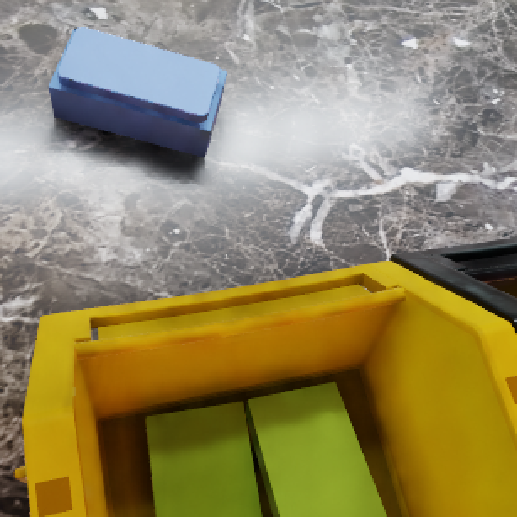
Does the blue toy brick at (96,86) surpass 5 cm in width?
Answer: no
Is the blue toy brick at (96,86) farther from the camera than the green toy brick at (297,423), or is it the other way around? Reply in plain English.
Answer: The blue toy brick sits farther back.
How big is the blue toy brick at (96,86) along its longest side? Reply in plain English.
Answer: It comes to about 6.2 cm.
